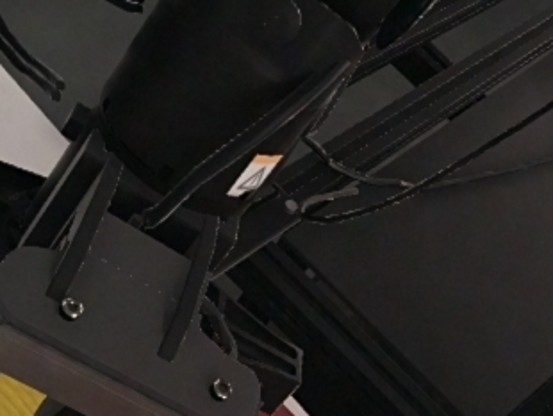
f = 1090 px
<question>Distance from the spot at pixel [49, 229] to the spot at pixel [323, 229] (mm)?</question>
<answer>Approximately 493 mm</answer>
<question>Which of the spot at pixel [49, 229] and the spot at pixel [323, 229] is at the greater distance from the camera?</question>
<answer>The spot at pixel [323, 229]</answer>
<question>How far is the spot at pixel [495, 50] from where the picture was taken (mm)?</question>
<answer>Approximately 1033 mm</answer>
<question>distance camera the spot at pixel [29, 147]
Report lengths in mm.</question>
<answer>Approximately 725 mm</answer>
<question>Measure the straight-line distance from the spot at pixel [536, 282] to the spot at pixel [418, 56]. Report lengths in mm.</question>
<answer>Approximately 263 mm</answer>
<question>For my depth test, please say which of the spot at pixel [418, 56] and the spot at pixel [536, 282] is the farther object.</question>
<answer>The spot at pixel [418, 56]</answer>
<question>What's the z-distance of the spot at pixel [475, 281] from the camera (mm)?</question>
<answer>Approximately 853 mm</answer>
